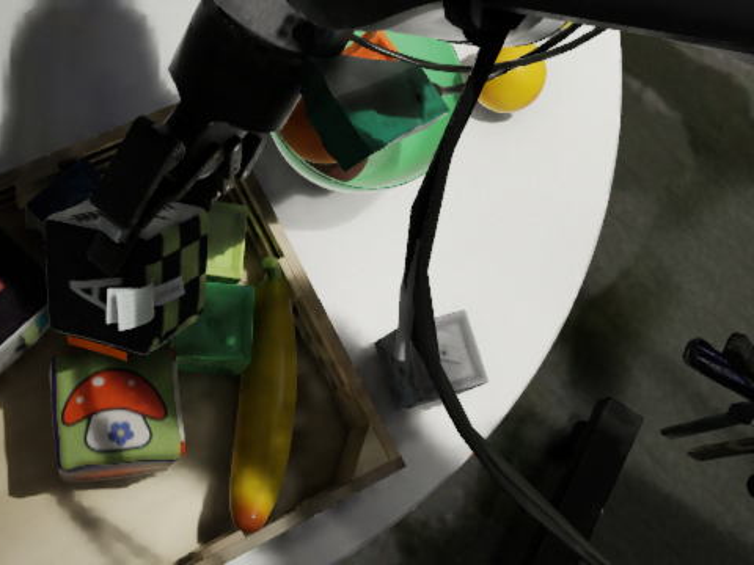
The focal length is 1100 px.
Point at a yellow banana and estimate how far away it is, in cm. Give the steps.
Position in the image: (259, 382)
Endpoints: (253, 533), (280, 271)
Size in pixels = √((280 − 253)² + (533 − 271)²) = 263 px
Actual size ≈ 17.9 cm
Depth = focal length × actual size ÷ size in pixels = 1100 × 17.9 ÷ 263 = 74.9 cm
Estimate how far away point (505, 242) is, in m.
0.870
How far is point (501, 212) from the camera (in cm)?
87.6
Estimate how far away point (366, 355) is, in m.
0.825
